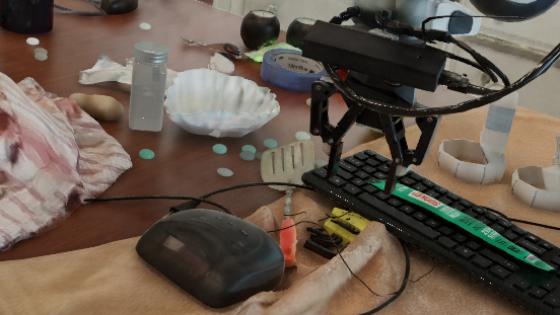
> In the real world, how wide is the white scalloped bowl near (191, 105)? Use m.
0.15 m.
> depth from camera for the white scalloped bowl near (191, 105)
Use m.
1.38 m.
